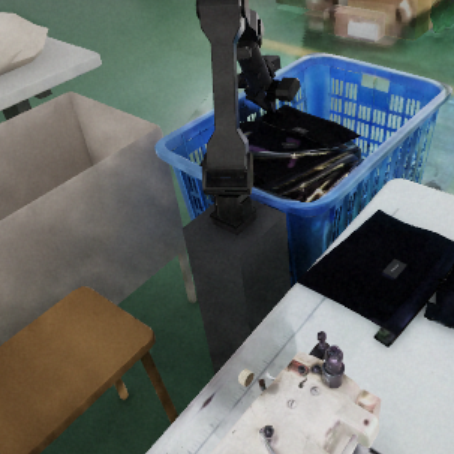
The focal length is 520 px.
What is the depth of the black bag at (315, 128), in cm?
131.5
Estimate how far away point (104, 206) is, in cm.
130.4
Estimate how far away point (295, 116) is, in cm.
133.5
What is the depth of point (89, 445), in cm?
140.0
